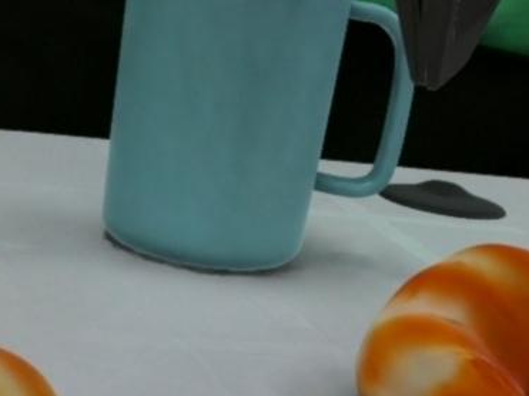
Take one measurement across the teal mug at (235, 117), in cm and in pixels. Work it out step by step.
True span ≈ 10.3 cm
Edges: (114, 104), (403, 137)
Span in pixels = √((403 − 114)² + (137 − 104)²) = 291 px
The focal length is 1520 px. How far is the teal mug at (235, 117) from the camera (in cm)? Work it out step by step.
Distance from the camera = focal length × true span / span in pixels = 1520 × 10.3 / 291 = 53.8 cm
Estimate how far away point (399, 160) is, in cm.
100.2
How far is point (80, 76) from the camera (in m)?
0.935
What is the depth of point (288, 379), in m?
0.411
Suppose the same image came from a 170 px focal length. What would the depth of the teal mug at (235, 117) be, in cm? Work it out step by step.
Distance from the camera = focal length × true span / span in pixels = 170 × 10.3 / 291 = 6.0 cm
